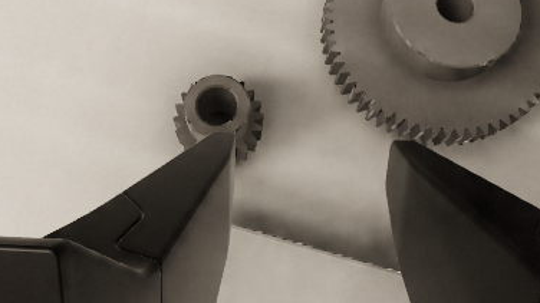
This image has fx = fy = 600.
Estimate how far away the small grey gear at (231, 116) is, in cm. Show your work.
True size ≈ 2.3 cm
Edges: (175, 107), (262, 122)
Size in the image = √((262 - 175)² + (122 - 107)²) = 88 px
Distance = focal length × true size / size in the image = 600 × 2.3 / 88 = 15.7 cm
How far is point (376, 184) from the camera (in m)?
0.155
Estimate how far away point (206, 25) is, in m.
0.169
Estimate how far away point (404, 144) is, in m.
0.104
